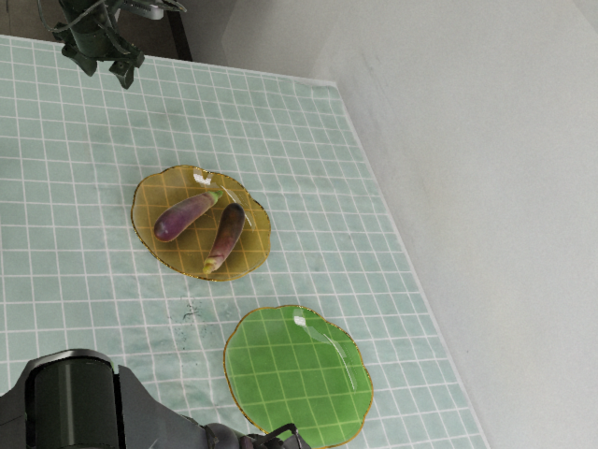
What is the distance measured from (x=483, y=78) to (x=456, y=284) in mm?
373

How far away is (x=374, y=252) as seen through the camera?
142.1 cm

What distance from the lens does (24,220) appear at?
1.15 m

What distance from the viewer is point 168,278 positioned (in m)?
1.19

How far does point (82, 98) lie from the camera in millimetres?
1371

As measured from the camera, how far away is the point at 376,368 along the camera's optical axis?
124.4cm

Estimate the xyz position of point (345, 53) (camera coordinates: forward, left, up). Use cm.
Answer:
(172.4, -10.8, 39.9)

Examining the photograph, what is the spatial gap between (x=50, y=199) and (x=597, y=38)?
88.2 centimetres

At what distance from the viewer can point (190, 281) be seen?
3.955ft

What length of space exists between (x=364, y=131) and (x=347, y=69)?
0.573 ft

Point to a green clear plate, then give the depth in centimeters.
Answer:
(310,371), 118.1 centimeters

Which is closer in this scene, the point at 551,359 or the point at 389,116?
the point at 551,359

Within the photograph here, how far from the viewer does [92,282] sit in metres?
1.13

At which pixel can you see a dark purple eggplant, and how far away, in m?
(217, 256), 1.210 m

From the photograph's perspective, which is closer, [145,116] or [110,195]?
[110,195]

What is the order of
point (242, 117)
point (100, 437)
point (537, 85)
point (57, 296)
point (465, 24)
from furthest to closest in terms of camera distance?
point (242, 117) → point (465, 24) → point (537, 85) → point (57, 296) → point (100, 437)

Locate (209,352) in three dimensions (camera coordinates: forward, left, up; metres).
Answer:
(1.136, 0.138, -0.197)

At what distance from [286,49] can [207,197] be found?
2.767 feet

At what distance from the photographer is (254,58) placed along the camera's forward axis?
7.180 ft
